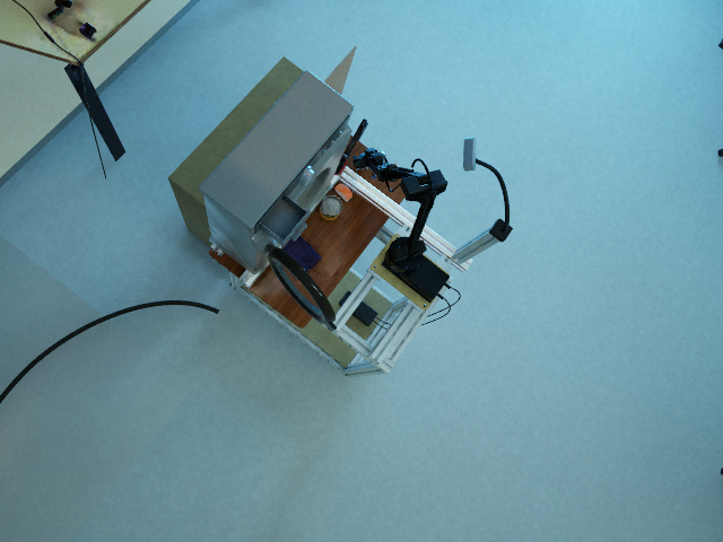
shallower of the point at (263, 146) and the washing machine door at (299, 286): point at (263, 146)
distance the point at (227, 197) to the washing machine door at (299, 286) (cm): 37
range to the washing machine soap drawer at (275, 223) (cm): 119
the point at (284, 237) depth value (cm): 119
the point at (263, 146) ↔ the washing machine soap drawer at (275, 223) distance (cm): 17
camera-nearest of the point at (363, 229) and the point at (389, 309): point at (363, 229)
